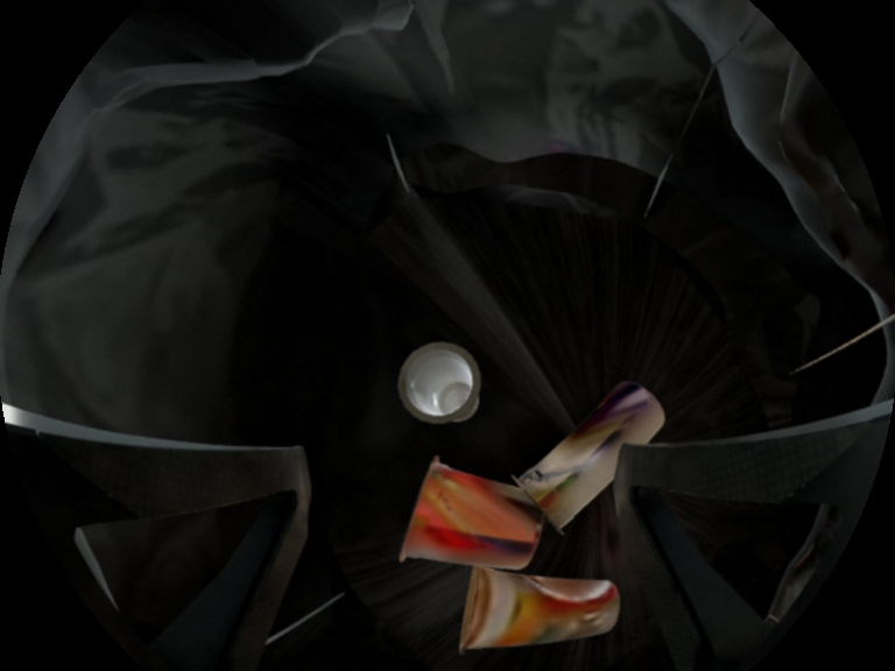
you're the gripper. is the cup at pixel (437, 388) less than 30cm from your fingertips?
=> Yes.
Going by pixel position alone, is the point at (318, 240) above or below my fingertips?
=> Above.
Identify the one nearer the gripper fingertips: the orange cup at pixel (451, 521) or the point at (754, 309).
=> The orange cup at pixel (451, 521).
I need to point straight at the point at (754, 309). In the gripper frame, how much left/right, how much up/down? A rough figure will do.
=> Right 24cm, then up 5cm.
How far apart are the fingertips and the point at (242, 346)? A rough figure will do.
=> 13cm.
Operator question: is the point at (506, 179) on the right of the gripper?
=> Yes.
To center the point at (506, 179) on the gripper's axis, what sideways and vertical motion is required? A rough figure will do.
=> Right 5cm, then up 16cm.
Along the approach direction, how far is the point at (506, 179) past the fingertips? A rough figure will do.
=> 20cm.
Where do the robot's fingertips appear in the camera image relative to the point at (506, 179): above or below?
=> Below.
